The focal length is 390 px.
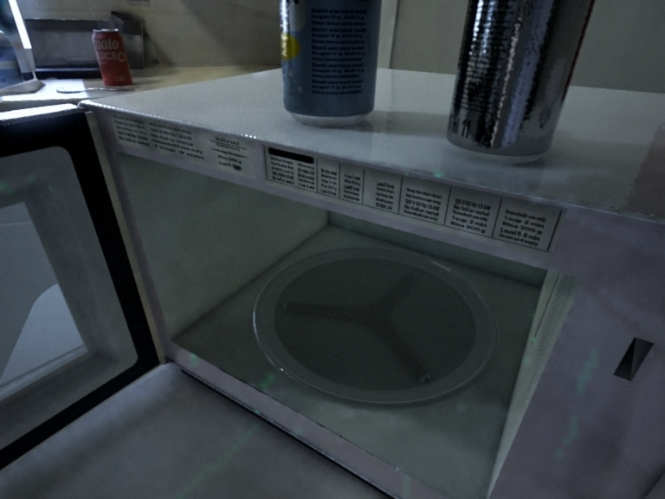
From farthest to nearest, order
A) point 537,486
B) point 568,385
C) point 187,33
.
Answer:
point 187,33, point 537,486, point 568,385

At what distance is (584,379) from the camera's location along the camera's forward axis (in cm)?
20.2

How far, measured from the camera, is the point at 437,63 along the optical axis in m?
0.85

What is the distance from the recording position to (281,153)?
0.24 metres

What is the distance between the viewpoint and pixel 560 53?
0.18m

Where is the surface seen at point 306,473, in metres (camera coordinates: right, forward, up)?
(-0.024, 0.375, -0.213)

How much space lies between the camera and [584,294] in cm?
18.2

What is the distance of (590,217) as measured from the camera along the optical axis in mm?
166

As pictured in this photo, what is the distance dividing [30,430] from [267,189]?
1.068 ft

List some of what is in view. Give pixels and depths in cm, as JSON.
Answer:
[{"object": "short blue can", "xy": [343, 95], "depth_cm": 25.3}, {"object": "glass microwave turntable", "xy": [408, 302], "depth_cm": 51.6}, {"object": "tall silver can", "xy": [532, 35], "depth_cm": 17.4}, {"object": "red drink can", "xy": [112, 45], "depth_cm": 94.0}]

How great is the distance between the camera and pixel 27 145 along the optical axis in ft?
0.94

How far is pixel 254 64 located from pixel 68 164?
1.26 meters

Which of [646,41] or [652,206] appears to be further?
[646,41]

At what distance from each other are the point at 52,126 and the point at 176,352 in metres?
0.26

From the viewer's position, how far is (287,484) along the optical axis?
1.200 feet

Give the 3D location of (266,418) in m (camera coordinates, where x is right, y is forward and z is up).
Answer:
(-0.068, 0.405, -0.174)

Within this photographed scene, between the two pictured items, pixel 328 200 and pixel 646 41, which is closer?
pixel 328 200

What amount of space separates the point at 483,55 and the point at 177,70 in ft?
4.26
